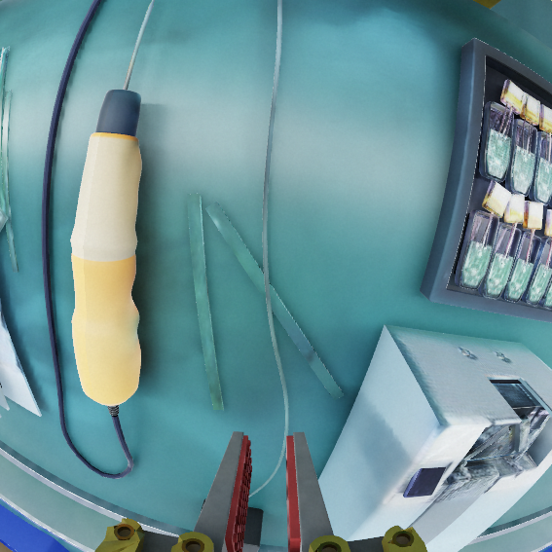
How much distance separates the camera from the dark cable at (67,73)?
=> approximately 134 mm
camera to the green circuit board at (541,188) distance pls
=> approximately 127 mm
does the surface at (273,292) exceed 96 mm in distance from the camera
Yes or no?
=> yes
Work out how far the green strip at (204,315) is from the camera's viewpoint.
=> approximately 182 mm
